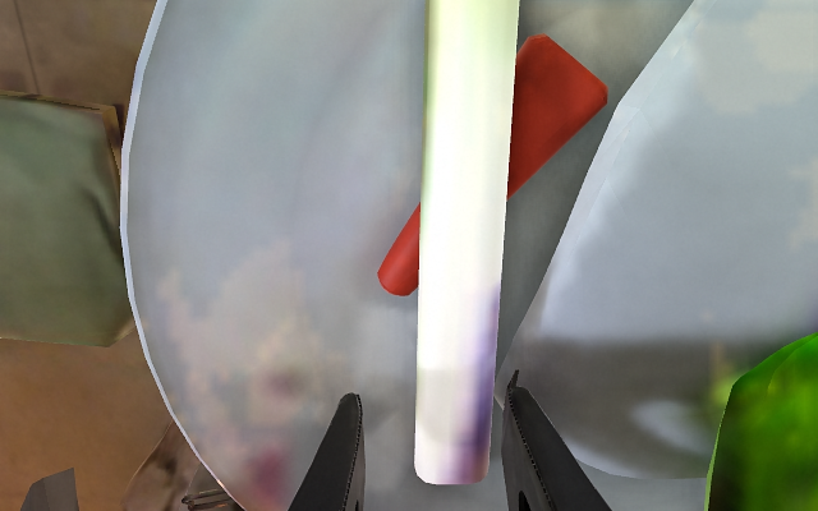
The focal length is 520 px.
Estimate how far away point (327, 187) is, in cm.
9.8
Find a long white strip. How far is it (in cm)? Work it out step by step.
Pixel: (460, 262)
Edge pixels: (419, 240), (503, 242)
Apparent size = sqrt((503 - 419)**2 + (242 - 240)**2) = 84 px
Actual size ~ 1.5 cm
Distance = focal length * actual size / apparent size = 520 * 1.5 / 84 = 9.3 cm
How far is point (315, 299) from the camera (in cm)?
10.9
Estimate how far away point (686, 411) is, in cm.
10.5
